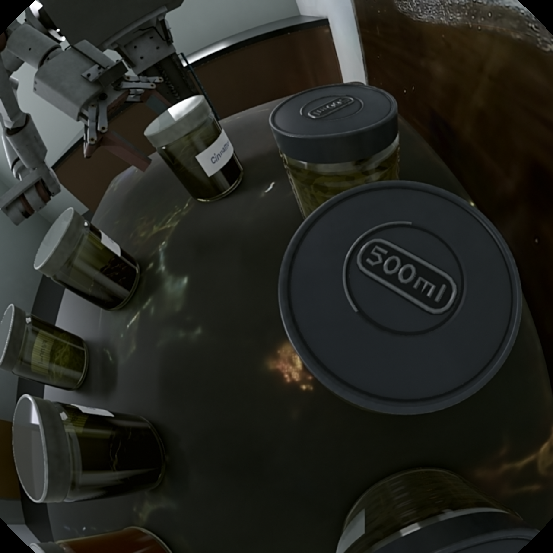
Range to the clear fennel jar at pixel 52,367 (m)?
about 0.190 meters
How far does pixel 471,303 lie from the point of view of this shot (m)?
about 0.062 meters
Is the camera more than 0.2 meters away from pixel 462,207?
no
Compute the depth of pixel 75,96 in camera coordinates. Give it in m.
about 0.152 meters
How much depth separates pixel 437,298 from pixel 370,26 (m)?
about 0.355 meters
depth from camera for pixel 81,116
Give it in m.
about 0.178 meters
What distance separates pixel 355,257 from the camera (m)?
about 0.084 meters
Could you work out the distance between pixel 81,116 and the clear fennel jar at pixel 52,367 (m)?
about 0.279 meters
